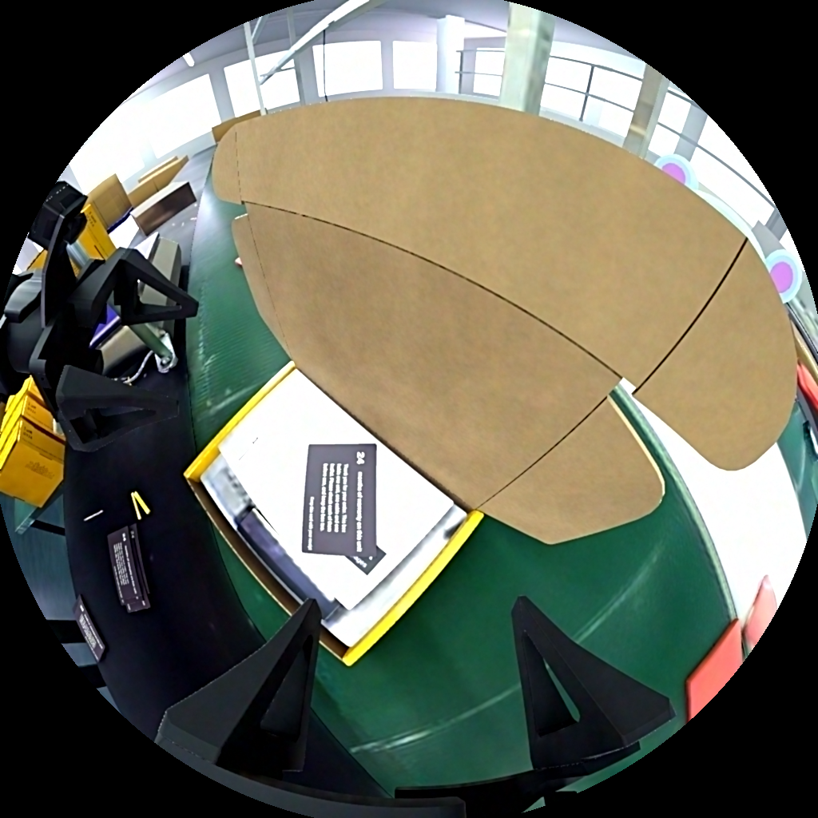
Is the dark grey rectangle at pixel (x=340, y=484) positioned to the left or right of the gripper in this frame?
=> left
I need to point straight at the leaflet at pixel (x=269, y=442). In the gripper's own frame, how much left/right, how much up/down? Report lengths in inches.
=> left 4.5, up 0.4
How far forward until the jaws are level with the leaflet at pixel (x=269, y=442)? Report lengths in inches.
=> 5.0
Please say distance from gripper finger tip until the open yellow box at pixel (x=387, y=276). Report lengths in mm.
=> 127
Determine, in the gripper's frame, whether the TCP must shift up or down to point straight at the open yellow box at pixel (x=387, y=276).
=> up
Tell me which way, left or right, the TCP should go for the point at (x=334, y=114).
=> left
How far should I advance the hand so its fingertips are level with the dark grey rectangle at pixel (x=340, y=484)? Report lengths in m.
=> 0.103
